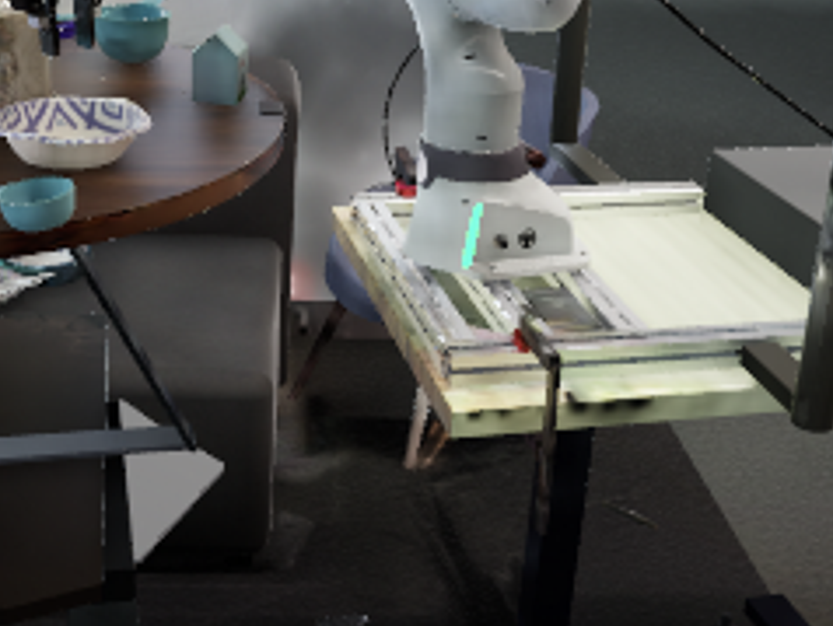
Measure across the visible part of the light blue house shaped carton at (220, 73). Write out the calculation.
Real size ≈ 8.1 cm
Endpoints: (220, 27), (220, 104)
Size in pixels = 104 - 27 = 77 px
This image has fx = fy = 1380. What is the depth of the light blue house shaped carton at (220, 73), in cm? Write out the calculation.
Depth = focal length · real size / size in pixels = 1380 · 8.1 / 77 = 145.2 cm
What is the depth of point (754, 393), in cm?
146.1
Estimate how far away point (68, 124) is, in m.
1.349
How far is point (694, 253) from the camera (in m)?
1.820
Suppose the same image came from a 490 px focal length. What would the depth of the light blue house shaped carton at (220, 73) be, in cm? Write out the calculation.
Depth = focal length · real size / size in pixels = 490 · 8.1 / 77 = 51.5 cm
